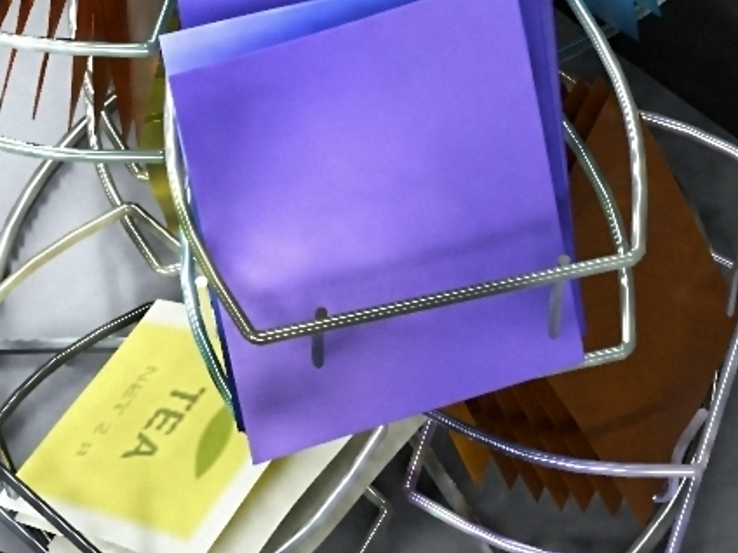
> the camera and the wire tea rack at x=677, y=498 more than 0.56m apart? Return a boolean.
true
> Which one is more in the foreground, the surface at x=495, y=541 or the surface at x=392, y=306?
the surface at x=392, y=306
> At what distance from the camera does the surface at x=221, y=491 appear? (Unit: m)
1.125m
> what depth is the surface at x=382, y=487 at
(Unit: m)
1.174m
> For my depth test, please say which of the surface at x=68, y=470 and the surface at x=394, y=53 is the farther object.
the surface at x=68, y=470
> How much distance separates the camera from the surface at x=61, y=329? (Unit: m)
1.193m
> Give the 3D distance separating the surface at x=394, y=53 and the wire tea rack at x=677, y=498. (Unit: m)
0.189m
> Calculate the distance from the surface at x=392, y=306 to the surface at x=221, y=491. (Unit: m)
0.134m
